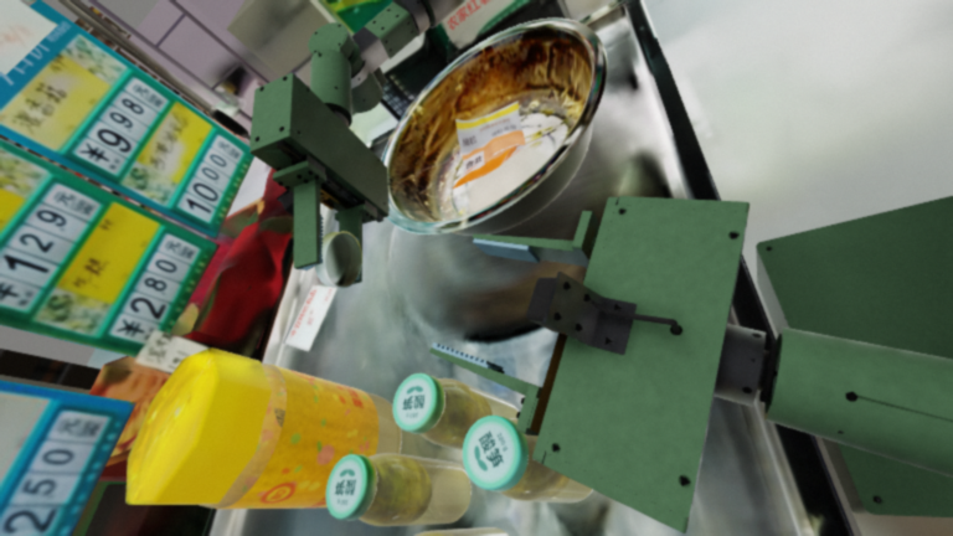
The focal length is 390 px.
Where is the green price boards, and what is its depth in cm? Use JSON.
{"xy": [85, 258], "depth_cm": 56.0}
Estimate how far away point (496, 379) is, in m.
0.232
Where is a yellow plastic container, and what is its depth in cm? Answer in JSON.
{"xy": [187, 438], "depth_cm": 34.0}
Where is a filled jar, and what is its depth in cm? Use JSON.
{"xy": [395, 504], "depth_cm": 35.4}
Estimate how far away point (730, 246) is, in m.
0.189
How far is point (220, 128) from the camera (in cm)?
76.5
